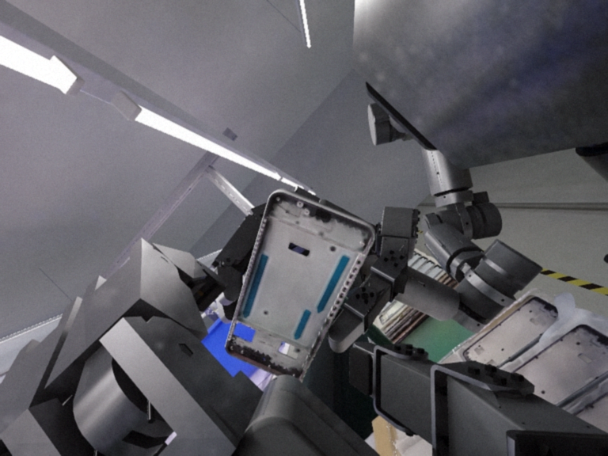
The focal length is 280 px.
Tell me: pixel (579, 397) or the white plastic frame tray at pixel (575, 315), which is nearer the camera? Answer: pixel (579, 397)
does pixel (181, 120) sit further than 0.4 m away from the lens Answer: yes
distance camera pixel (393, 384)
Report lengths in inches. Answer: 5.6 in
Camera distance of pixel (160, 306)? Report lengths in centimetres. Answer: 6.6 cm
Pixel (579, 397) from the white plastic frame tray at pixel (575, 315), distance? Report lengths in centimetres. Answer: 12.4 cm
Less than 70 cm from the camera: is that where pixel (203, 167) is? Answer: no
